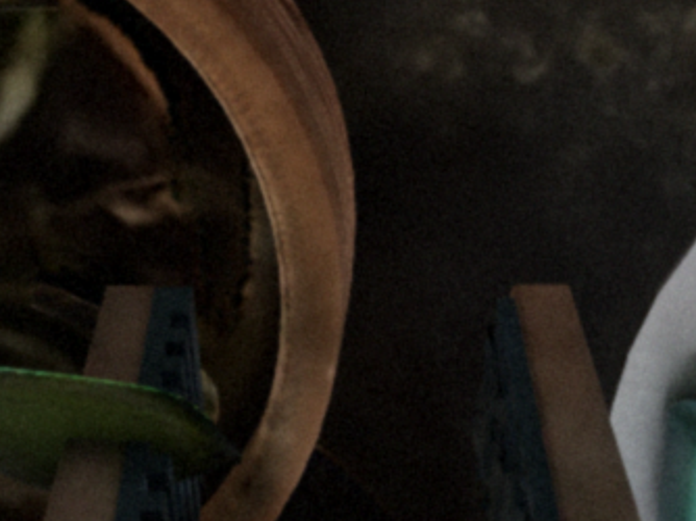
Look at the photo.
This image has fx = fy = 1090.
(1) The spot at (x=342, y=15) closer than 10 centimeters to the lens? Return a boolean.
Solution: False
(2) Determine whether the spot at (x=459, y=11) is positioned farther from the camera than the spot at (x=17, y=171). Return a boolean.
Solution: True
(3) How far off is the spot at (x=196, y=361) from whoever took this picture in cm?
Solution: 12
(4) Now find how far the spot at (x=342, y=15) is from the spot at (x=465, y=413). Report lengths in cm.
Solution: 9
